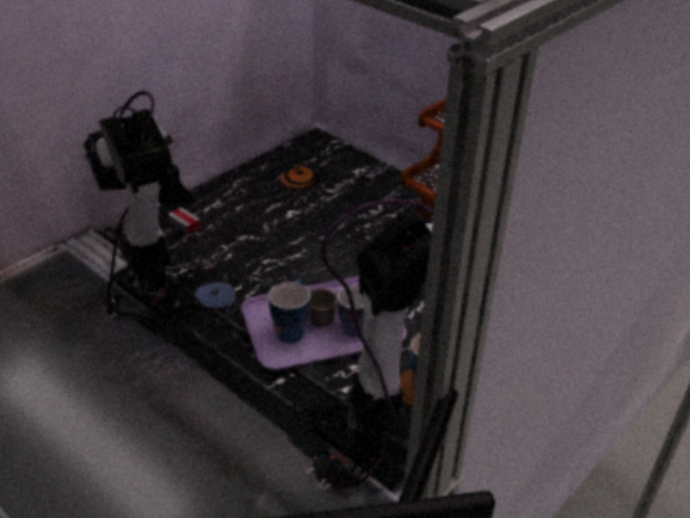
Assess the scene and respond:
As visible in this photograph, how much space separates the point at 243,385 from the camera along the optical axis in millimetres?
1559

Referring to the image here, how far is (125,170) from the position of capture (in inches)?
57.02

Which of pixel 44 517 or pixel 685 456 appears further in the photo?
pixel 685 456

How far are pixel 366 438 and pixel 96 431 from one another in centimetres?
49.2

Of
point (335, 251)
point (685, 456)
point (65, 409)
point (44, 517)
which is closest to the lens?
point (44, 517)

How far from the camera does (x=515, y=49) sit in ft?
1.744

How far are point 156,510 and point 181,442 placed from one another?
0.143 meters

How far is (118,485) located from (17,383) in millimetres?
331

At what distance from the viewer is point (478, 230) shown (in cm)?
61.1

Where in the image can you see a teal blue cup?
(288, 302)

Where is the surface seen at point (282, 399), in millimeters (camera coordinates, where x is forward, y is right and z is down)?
(1532, -118, 265)

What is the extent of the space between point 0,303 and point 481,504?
1.493 metres

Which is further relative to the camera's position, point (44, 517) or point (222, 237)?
point (222, 237)

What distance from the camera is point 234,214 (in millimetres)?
2007

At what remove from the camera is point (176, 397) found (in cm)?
153.1

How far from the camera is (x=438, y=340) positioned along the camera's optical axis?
684 millimetres

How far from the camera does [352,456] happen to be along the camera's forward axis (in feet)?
4.634

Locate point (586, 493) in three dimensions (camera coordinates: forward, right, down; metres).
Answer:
(2.287, 0.682, 0.663)
